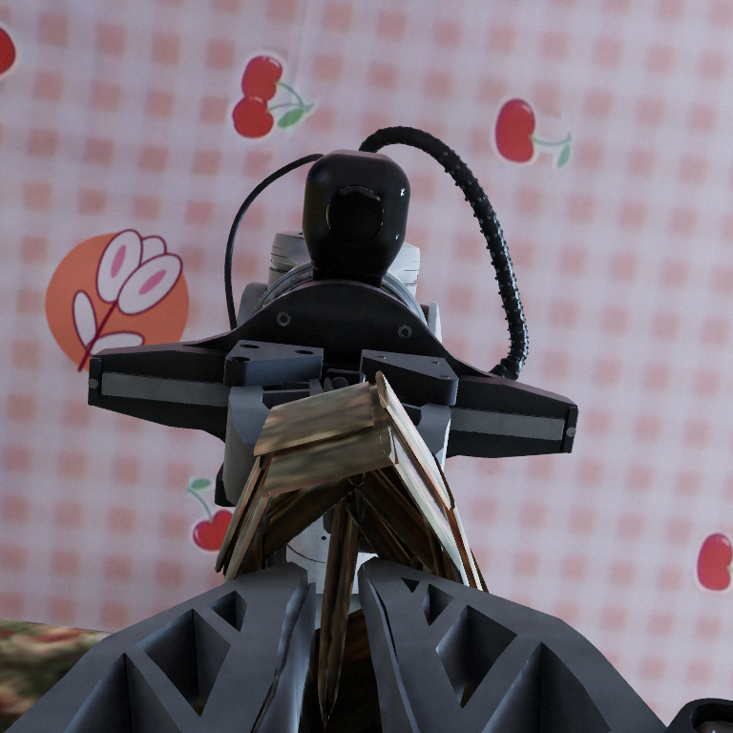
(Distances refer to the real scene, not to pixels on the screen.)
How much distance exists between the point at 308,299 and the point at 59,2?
52.4 cm

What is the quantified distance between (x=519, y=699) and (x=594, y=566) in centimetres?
68.2

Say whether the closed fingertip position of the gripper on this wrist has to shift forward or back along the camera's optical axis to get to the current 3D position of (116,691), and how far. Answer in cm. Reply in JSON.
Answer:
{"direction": "back", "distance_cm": 4.1}

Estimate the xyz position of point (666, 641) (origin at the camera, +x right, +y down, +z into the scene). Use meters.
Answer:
(0.288, 0.264, 0.725)

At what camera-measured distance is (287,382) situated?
20.3 cm

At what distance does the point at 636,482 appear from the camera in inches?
27.85

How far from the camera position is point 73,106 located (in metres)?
0.626

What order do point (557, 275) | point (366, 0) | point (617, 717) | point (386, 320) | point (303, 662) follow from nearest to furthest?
point (617, 717) → point (303, 662) → point (386, 320) → point (366, 0) → point (557, 275)

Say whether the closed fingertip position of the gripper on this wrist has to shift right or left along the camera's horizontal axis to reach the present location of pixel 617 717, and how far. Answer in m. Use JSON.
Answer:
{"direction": "right", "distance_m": 0.028}

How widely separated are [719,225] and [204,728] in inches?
28.44

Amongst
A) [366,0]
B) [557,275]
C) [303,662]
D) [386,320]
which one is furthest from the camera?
[557,275]

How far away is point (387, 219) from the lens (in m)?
0.240

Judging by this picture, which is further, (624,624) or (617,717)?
(624,624)

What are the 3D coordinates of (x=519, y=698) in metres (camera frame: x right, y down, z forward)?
(0.016, 0.034, 0.077)

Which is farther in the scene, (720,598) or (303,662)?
(720,598)

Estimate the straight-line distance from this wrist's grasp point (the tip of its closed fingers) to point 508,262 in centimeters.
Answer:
18.7

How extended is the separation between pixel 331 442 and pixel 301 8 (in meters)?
0.589

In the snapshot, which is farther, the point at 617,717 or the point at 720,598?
the point at 720,598

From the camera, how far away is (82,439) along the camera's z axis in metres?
0.666

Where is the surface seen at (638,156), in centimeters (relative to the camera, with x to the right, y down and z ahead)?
(24.1, -18.7, 67.1)

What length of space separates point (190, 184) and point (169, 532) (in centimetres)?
30.8

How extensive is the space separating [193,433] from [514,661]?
0.624 meters

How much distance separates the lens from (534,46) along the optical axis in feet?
2.083

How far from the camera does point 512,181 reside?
678 millimetres

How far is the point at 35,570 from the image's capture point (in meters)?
0.683

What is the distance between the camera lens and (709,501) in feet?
2.337

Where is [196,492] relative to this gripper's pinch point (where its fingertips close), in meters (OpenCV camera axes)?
(-0.148, 0.077, 0.557)
